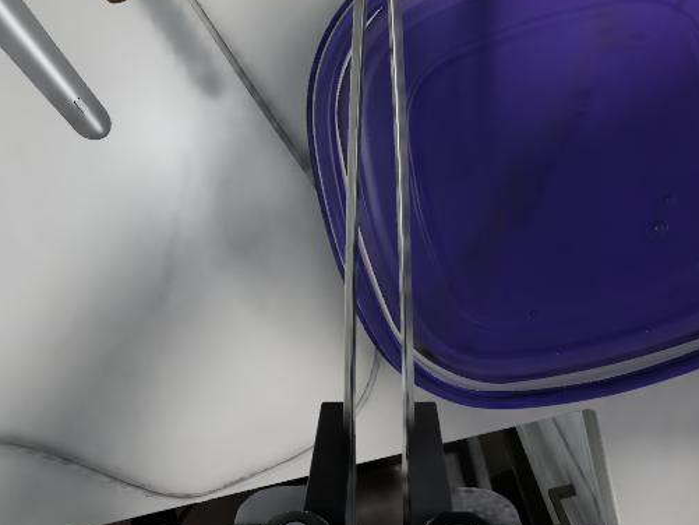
1. What's the z-distance of the surface at x=634, y=157 from the camera?
I'd say 21.8 cm.
2. Which one is deeper in the image, the surface at x=327, y=313 or the surface at x=507, y=78?
The surface at x=327, y=313, it's more distant.
3. Is the surface at x=394, y=451 farther from the camera than the surface at x=576, y=136?
Yep.
4. The surface at x=634, y=157 from the surface at x=394, y=451, distance?
Roughly 17.6 cm.
5. Quick check: how far is the surface at x=472, y=366 from the surface at x=680, y=250?
I get 8.7 cm.
6. How far does the camera sit from the surface at x=680, y=250?
22.7 cm from the camera.
